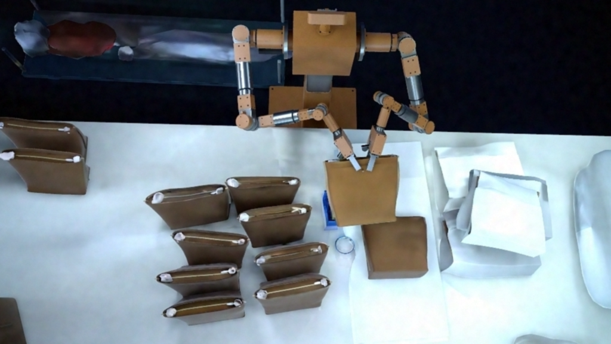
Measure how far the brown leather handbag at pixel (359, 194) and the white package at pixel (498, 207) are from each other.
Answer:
About 63 centimeters.
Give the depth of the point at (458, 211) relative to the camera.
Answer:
About 256 centimeters.
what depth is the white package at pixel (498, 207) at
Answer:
About 233 centimeters.
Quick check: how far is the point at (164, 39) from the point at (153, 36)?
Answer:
About 9 centimeters.
